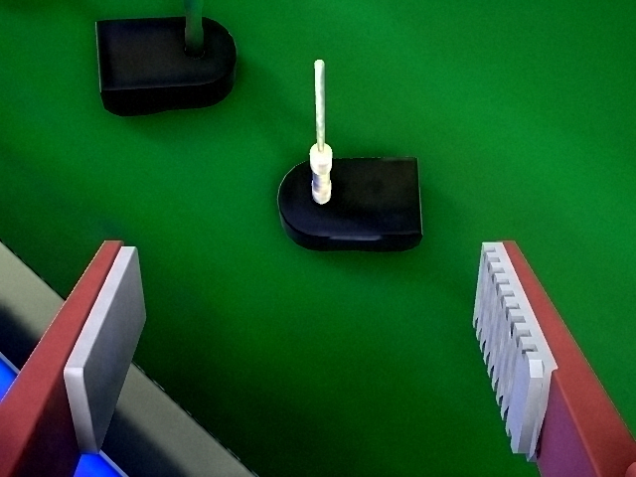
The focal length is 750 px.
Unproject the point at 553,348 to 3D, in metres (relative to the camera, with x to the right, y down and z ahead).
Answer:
(0.038, 0.018, 0.121)

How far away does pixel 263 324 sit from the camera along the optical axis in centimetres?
24.0

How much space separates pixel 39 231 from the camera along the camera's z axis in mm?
244

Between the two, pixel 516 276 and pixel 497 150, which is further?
pixel 497 150

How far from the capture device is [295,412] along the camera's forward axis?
0.764 ft

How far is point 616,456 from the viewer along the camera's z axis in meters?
0.100

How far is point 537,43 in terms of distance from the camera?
27.6 centimetres

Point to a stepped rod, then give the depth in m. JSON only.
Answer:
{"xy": [320, 199], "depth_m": 0.229}

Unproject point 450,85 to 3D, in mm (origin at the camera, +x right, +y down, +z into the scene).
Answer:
(48, -55, 269)

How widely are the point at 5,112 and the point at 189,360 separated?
0.348ft

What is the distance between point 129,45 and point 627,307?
0.186 m

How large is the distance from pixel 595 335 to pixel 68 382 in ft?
0.602

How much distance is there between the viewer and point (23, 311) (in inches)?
9.19

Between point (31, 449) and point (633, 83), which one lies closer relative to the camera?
point (31, 449)

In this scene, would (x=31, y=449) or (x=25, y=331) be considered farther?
(x=25, y=331)

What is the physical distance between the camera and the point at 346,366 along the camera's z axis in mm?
238

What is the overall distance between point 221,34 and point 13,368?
12.5cm

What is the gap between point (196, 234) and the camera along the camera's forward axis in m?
0.247
